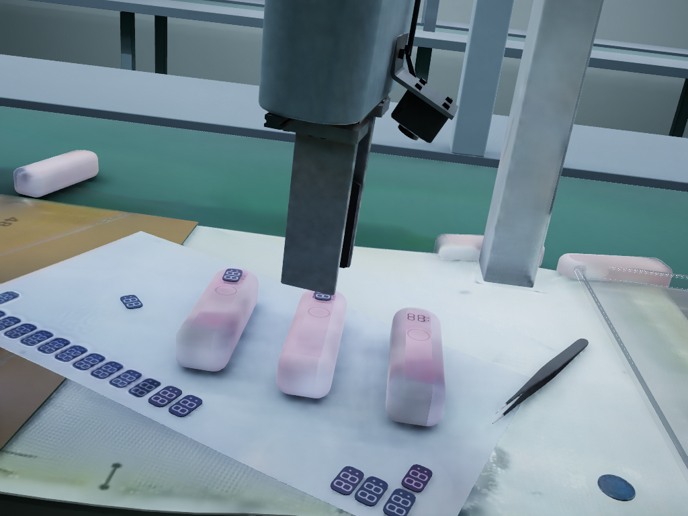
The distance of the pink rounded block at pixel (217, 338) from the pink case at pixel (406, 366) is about 104 millimetres.
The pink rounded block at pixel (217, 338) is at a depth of 374 millimetres.
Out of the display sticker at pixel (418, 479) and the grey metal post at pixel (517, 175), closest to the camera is the display sticker.
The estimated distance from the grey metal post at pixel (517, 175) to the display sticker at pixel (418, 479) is 269 millimetres.
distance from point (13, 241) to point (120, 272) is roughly 99 millimetres
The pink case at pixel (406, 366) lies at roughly 367 millimetres from the camera.
